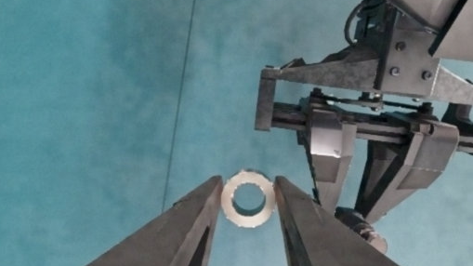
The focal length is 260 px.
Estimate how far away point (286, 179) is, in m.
0.117
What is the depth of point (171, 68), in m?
0.267
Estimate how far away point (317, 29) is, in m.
0.271
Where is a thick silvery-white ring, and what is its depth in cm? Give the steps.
Position in the image: (257, 214)
Endpoints: (248, 168), (248, 226)
Size in pixels = 226 - 168 = 58 px
Real size ≈ 2.6 cm
Depth = focal length · real size / size in pixels = 260 · 2.6 / 58 = 11.7 cm
